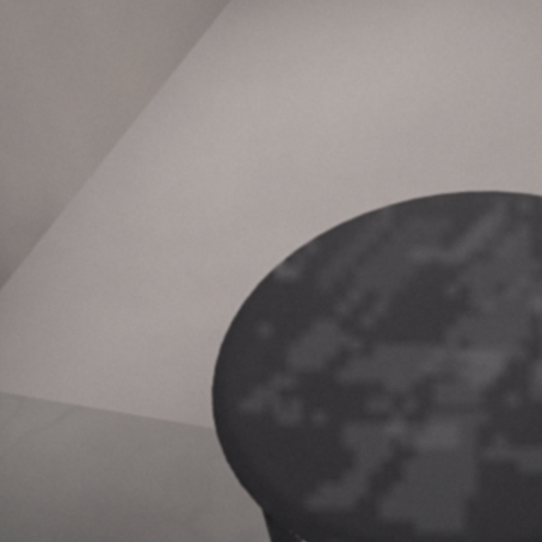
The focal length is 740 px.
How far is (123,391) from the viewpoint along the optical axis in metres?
1.183

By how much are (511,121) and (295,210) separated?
0.445 metres

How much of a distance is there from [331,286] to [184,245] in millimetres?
907

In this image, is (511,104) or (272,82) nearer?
(511,104)

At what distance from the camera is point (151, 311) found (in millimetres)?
1311

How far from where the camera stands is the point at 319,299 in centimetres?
54.0

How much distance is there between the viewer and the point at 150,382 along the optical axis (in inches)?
46.56

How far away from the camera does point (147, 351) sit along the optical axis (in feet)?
4.067

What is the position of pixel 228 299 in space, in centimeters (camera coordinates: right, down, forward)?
(-7.1, 5.2, 128.2)

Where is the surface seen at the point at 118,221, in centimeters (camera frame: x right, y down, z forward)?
(-30.6, -9.4, 154.8)

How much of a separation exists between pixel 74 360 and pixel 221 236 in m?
0.356

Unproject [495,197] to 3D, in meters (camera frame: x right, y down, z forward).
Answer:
(0.172, -0.055, 0.573)

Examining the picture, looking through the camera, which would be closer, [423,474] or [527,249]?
[423,474]

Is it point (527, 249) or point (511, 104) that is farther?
point (511, 104)

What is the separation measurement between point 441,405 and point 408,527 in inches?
3.35

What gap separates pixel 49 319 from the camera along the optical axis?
1.371 metres

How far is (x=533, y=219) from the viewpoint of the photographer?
543 millimetres

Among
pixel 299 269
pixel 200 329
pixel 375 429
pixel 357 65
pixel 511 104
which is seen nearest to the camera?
pixel 375 429

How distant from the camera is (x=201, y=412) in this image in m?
1.106

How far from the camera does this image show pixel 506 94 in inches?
59.85

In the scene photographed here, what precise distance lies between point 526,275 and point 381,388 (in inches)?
5.21

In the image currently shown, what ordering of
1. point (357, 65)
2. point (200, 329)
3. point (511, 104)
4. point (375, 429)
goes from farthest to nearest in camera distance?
point (357, 65), point (511, 104), point (200, 329), point (375, 429)

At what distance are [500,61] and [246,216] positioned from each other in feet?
2.118
